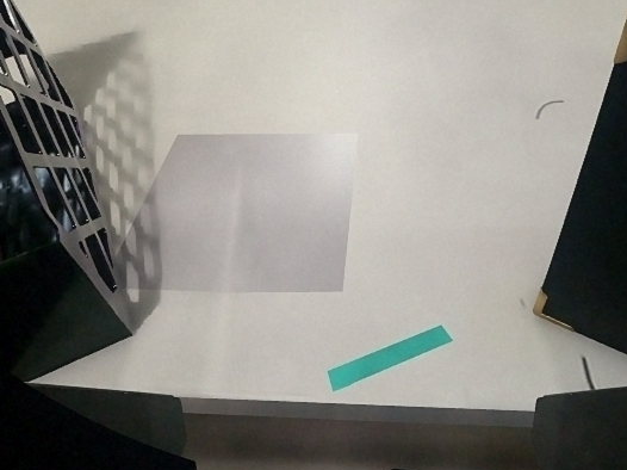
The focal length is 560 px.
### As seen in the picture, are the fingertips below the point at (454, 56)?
Yes.

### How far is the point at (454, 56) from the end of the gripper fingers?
44.4 cm.

